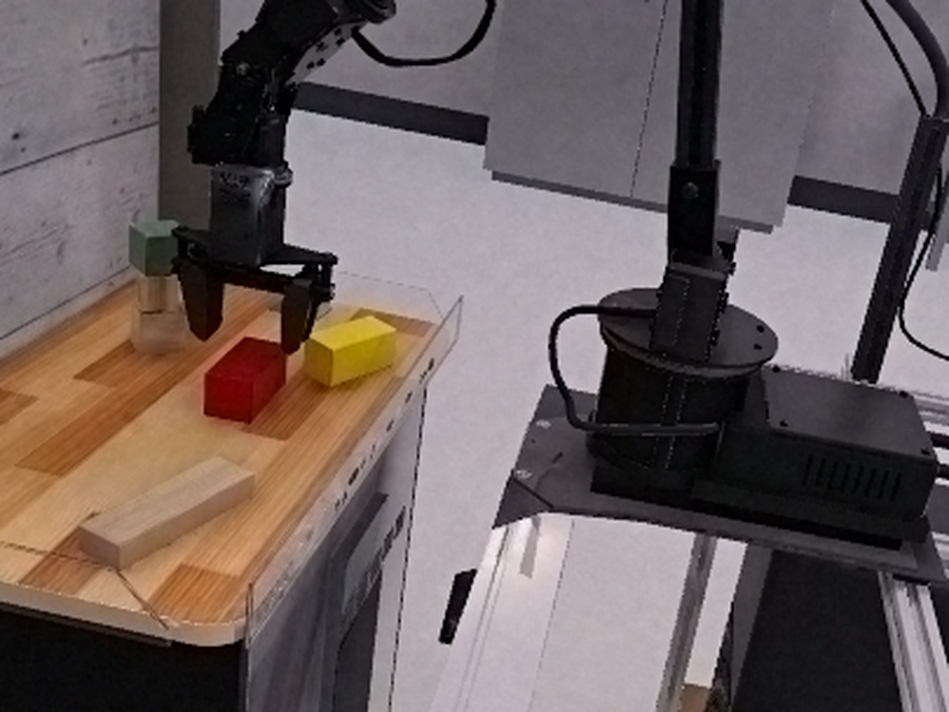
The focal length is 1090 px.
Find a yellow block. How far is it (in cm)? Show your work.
Pixel: (324, 347)
Edge pixels: (302, 365), (395, 337)
Span in pixels = sqrt((395 - 302)**2 + (365 - 337)**2) = 97 px
Real span ~ 6.6 cm
Depth = focal length * real span / span in pixels = 1090 * 6.6 / 97 = 74.2 cm
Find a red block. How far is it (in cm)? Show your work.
Pixel: (247, 385)
Edge pixels: (222, 358), (266, 402)
Span in pixels = sqrt((266 - 222)**2 + (402 - 358)**2) = 62 px
Real span ~ 3.8 cm
Depth = focal length * real span / span in pixels = 1090 * 3.8 / 62 = 66.8 cm
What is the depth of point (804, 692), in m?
0.792
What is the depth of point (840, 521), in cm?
60.4
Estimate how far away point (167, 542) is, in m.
0.543
